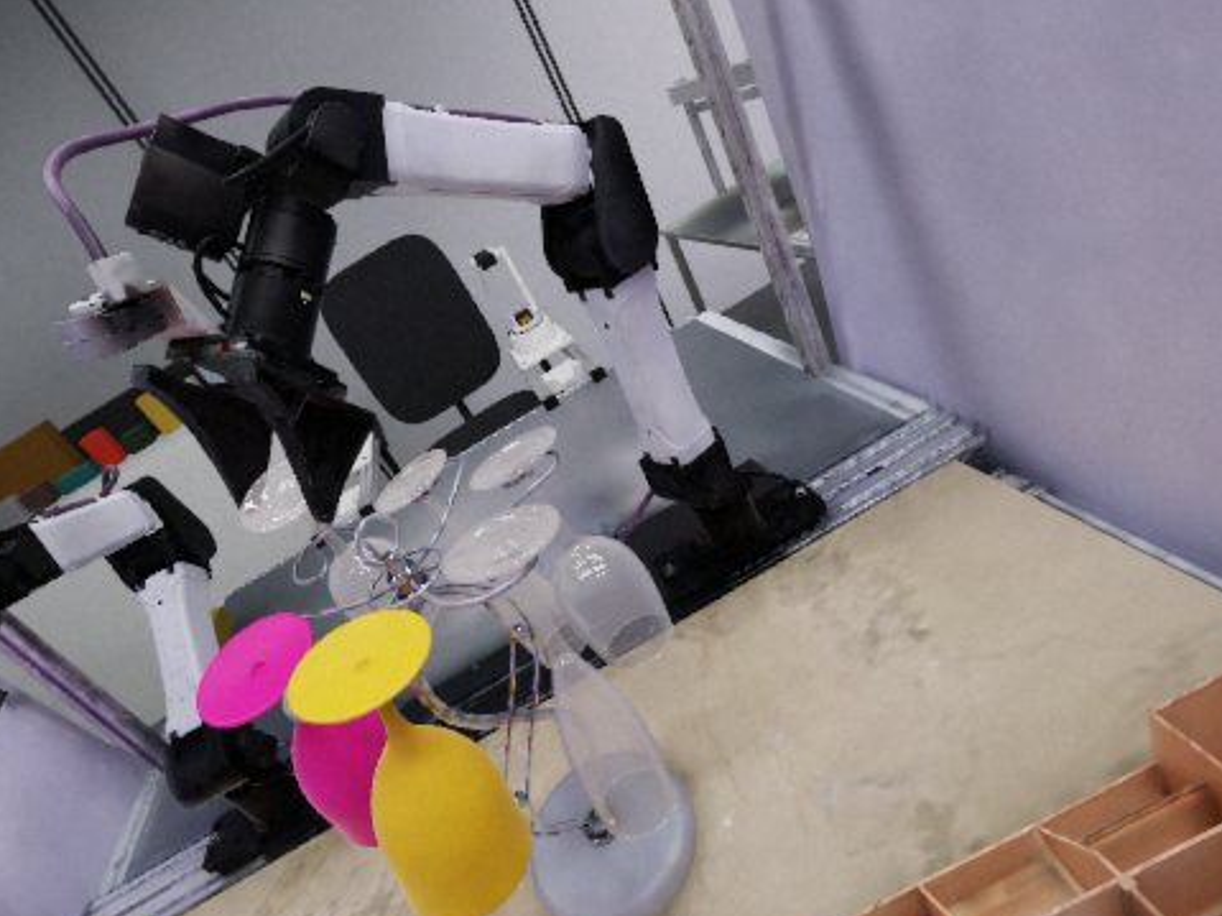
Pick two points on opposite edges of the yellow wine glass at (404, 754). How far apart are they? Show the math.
Real size ~ 18.3 cm
Edge pixels: (339, 627), (487, 915)
Apparent size = sqrt((487 - 339)**2 + (915 - 627)**2) = 324 px
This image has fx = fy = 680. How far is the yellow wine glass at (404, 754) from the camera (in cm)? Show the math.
Depth = focal length * real size / apparent size = 680 * 18.3 / 324 = 38.4 cm
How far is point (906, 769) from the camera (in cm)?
51.8
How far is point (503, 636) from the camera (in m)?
0.873
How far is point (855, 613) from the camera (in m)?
0.651
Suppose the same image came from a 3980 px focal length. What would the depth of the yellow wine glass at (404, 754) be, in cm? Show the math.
Depth = focal length * real size / apparent size = 3980 * 18.3 / 324 = 224.8 cm
